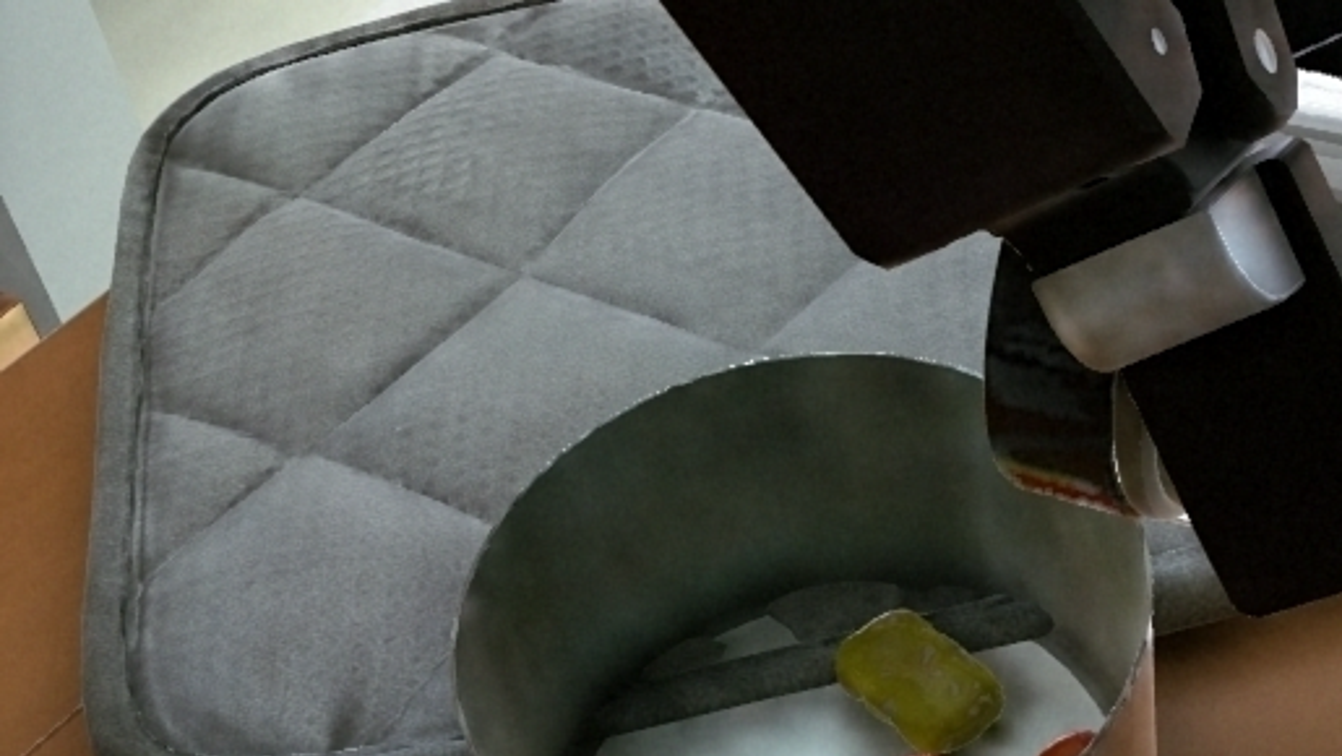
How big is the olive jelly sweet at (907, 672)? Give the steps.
Physical span ≈ 2.3 cm
Edges: (855, 631), (982, 733)
Apparent span = √((982 − 855)² + (733 − 631)²) = 163 px
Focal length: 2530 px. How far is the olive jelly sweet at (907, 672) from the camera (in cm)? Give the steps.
Depth = focal length × physical span ÷ apparent span = 2530 × 2.3 ÷ 163 = 35.7 cm
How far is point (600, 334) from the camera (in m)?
0.406
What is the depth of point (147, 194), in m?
0.464
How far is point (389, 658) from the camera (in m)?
0.360
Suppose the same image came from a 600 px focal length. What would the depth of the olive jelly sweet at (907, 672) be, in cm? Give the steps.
Depth = focal length × physical span ÷ apparent span = 600 × 2.3 ÷ 163 = 8.5 cm
